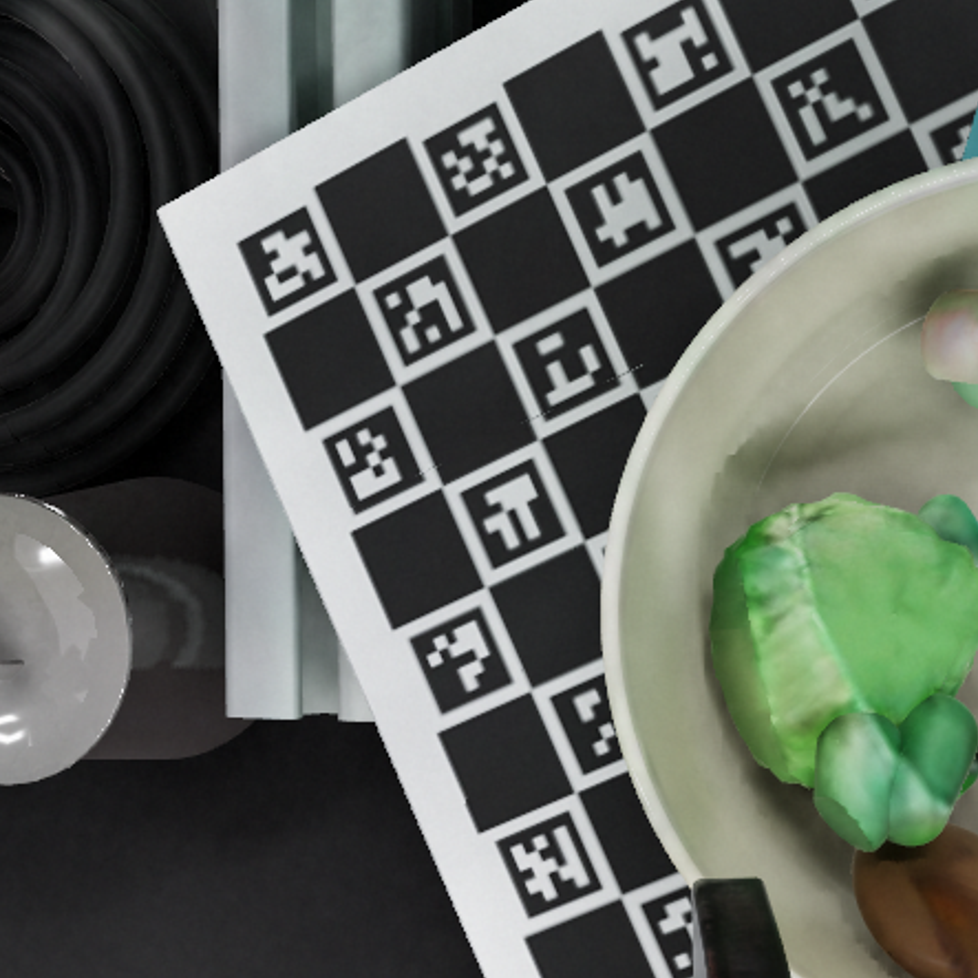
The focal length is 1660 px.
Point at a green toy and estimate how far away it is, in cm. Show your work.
Pixel: (809, 610)
Endpoints: (850, 845), (857, 497)
Size in pixels = sqrt((857 - 850)^2 + (845 - 497)^2) = 348 px
Physical size: about 5.4 cm
Distance = focal length * physical size / size in pixels = 1660 * 5.4 / 348 = 25.8 cm
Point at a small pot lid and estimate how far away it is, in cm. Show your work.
Pixel: (43, 628)
Endpoints: (0, 494), (0, 783)
Size in pixels = 783 - 494 = 289 px
Physical size: about 5.5 cm
Distance = focal length * physical size / size in pixels = 1660 * 5.5 / 289 = 31.6 cm
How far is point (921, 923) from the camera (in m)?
0.244
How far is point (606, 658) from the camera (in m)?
0.233
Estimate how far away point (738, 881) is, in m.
0.164
